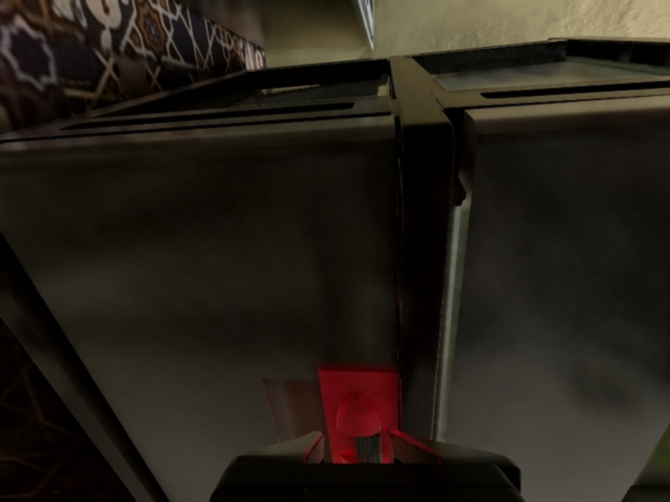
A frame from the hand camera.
Sideways, where's the point at (642, 65) compared to the fingertips? Round it. Answer: 8 in right
Sideways, where's the point at (204, 403) compared to the fingertips? Round it. Answer: 3 in left
Sideways, where's the point at (112, 342) compared to the fingertips? Round it. Answer: 4 in left
Going by the picture from the wrist, should the gripper shift up or shift down to point at the point at (642, 65)? Answer: up
Question for the scene: gripper goes 1 in ahead in its facing direction — is the point at (642, 65) still beyond it? Answer: yes
To point directly at the point at (112, 342), which way does the arm need to shift in the wrist camera view, upward or downward? Answer: up
